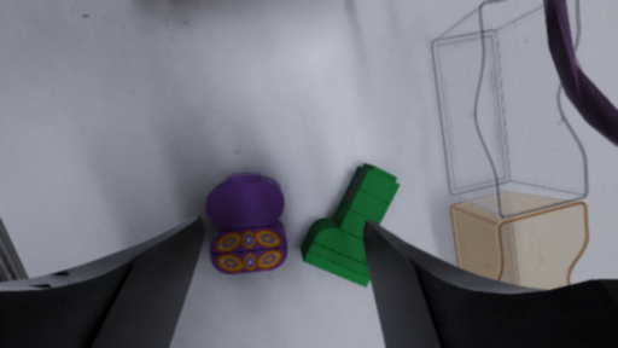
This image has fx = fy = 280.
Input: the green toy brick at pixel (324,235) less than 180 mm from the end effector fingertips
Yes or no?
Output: yes
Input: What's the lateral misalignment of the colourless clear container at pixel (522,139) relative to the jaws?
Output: 219 mm right
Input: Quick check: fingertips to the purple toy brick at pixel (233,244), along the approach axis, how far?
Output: 36 mm
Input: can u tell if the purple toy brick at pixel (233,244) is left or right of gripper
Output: left
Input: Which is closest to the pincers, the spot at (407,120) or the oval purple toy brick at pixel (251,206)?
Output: the oval purple toy brick at pixel (251,206)
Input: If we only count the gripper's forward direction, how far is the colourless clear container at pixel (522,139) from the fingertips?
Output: 122 mm
